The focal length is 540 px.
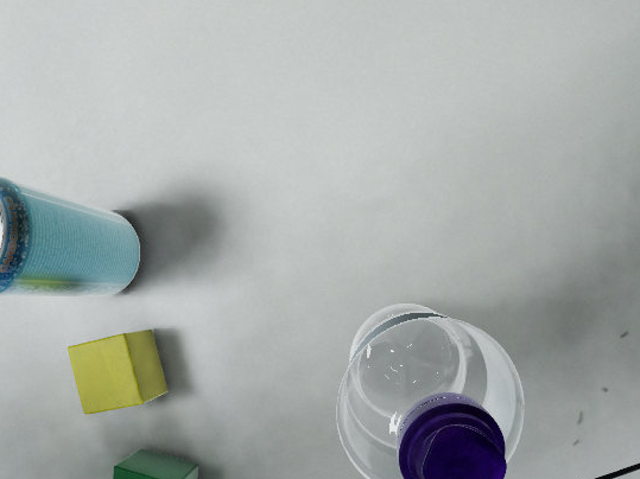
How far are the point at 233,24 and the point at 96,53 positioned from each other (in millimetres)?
124

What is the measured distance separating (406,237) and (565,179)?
131 mm

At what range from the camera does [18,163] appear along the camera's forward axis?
42.2 centimetres

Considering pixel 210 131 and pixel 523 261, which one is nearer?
pixel 523 261

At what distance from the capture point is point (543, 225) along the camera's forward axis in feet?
1.228

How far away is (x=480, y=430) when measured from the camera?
13.6 cm

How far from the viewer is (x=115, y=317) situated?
15.71 inches

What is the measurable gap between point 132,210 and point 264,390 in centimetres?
17.1

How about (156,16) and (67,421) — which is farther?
(156,16)

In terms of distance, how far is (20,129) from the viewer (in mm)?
425

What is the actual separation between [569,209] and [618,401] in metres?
0.154

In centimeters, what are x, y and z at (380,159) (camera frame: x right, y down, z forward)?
(4.4, -5.9, 39.1)

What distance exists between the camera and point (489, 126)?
15.16 inches

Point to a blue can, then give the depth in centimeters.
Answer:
[73, 246], 29.5 centimeters

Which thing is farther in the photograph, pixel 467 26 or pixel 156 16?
pixel 156 16

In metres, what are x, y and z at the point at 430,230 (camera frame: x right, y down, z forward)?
(0.079, -0.006, 0.382)

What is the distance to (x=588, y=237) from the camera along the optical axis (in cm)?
37.0

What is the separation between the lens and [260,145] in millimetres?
400

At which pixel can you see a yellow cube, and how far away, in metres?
(106, 372), 0.344 metres
